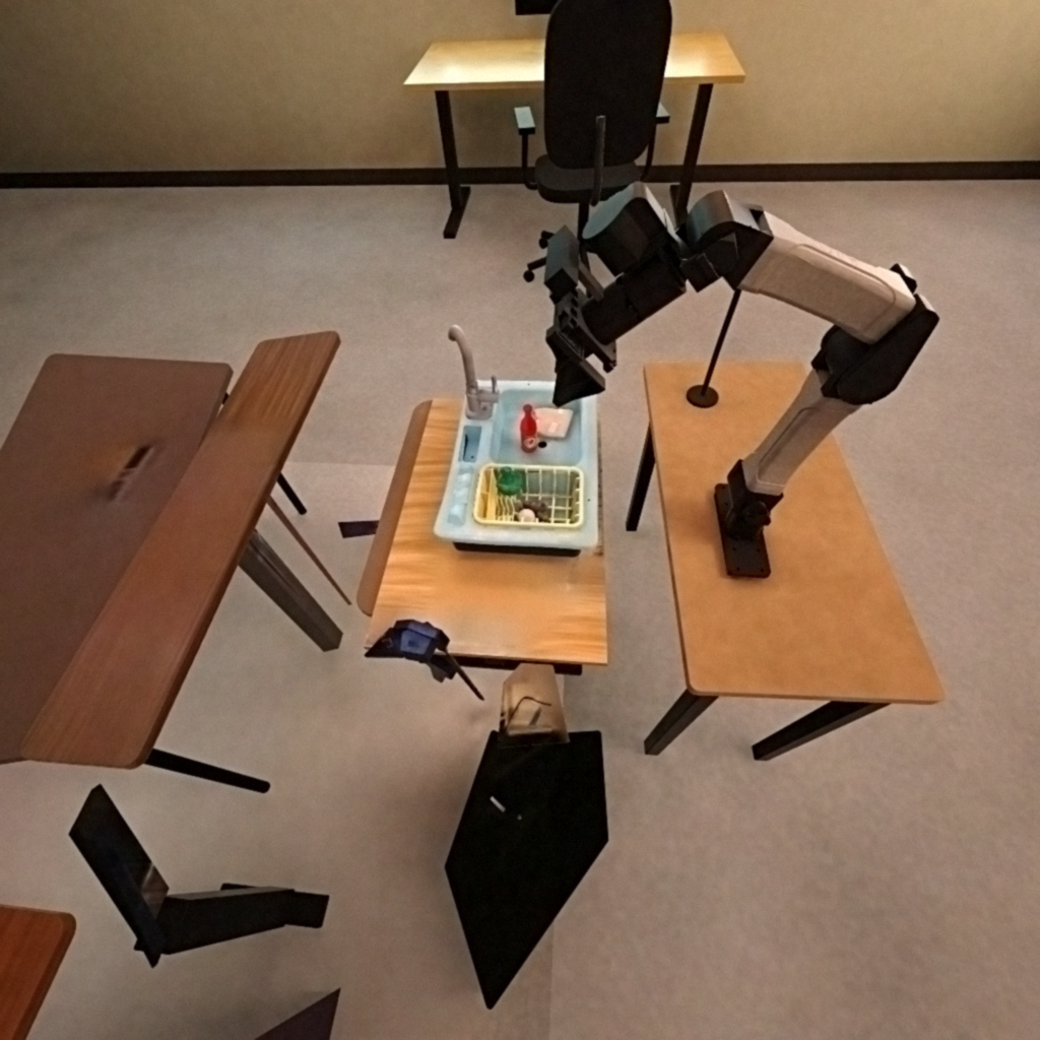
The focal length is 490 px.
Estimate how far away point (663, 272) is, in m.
0.51
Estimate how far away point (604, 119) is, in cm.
197.4
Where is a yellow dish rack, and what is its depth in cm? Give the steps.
Location: (484, 515)
Edges: (475, 494), (582, 498)
Apparent span = sqrt((582 - 475)^2 + (498 - 494)^2) = 107 px
Real span: about 18.4 cm
Distance from the camera = focal length * real span / apparent span = 490 * 18.4 / 107 = 84.3 cm
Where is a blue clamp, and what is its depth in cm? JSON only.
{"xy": [411, 632], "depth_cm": 72.9}
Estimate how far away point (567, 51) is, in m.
1.79
